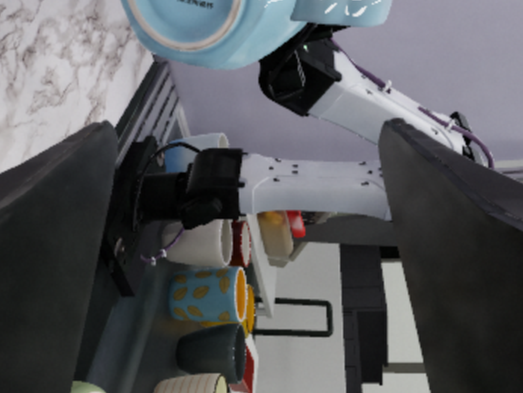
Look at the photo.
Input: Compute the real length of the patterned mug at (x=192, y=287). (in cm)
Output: 13.8 centimetres
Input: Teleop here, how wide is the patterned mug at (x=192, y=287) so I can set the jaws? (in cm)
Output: 7.9 centimetres
